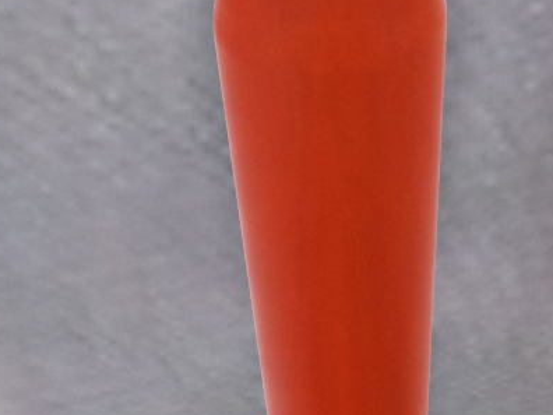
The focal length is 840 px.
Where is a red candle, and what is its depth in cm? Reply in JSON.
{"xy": [358, 148], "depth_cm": 4.0}
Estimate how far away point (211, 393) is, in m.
0.10
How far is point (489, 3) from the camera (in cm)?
6.6
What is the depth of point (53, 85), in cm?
7.0
